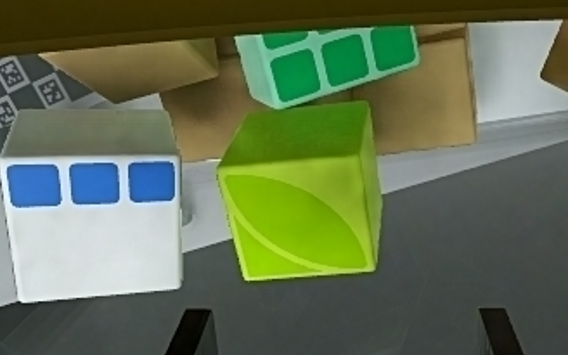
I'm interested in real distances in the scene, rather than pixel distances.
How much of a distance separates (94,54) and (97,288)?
0.316ft

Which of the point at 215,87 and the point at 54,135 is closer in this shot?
the point at 54,135

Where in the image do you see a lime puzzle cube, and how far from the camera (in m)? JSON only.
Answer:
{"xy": [324, 179], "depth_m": 0.244}

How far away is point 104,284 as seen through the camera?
0.822 feet

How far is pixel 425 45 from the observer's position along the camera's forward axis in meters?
0.316

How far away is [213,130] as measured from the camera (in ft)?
1.189

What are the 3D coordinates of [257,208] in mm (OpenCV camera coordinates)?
(-10, 12, 254)

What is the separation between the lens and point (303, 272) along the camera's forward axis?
0.262 metres

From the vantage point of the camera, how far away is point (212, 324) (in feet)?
0.538

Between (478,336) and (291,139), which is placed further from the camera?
(291,139)

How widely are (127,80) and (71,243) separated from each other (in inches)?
3.63

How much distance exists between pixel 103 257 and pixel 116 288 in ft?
0.047

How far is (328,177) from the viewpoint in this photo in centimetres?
24.4

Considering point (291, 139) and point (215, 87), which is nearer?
point (291, 139)

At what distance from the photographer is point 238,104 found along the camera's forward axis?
35.3 centimetres

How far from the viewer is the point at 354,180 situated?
0.796 feet

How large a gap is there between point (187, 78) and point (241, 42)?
1.95 inches

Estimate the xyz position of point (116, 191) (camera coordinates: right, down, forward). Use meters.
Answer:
(-0.058, 0.005, 0.238)
